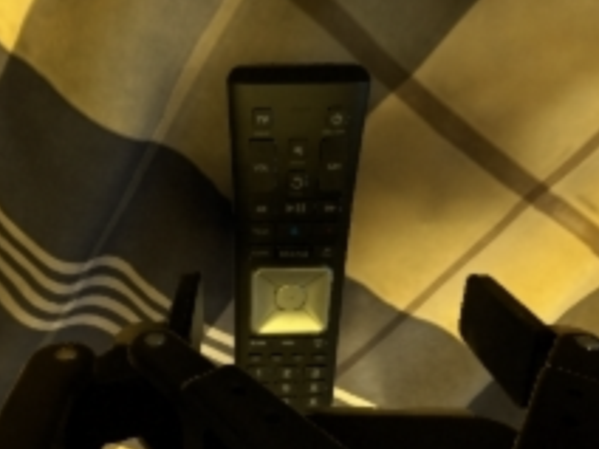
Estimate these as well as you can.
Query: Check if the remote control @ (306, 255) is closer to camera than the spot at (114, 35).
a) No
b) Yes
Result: a
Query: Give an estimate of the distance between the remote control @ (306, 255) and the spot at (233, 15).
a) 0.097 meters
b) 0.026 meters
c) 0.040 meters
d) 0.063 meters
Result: a
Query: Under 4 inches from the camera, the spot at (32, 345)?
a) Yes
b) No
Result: b
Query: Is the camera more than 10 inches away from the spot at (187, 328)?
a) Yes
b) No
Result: b
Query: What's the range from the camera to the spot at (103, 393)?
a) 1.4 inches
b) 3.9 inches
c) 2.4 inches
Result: b
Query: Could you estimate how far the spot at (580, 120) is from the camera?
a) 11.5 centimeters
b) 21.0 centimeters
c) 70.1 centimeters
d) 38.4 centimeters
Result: b
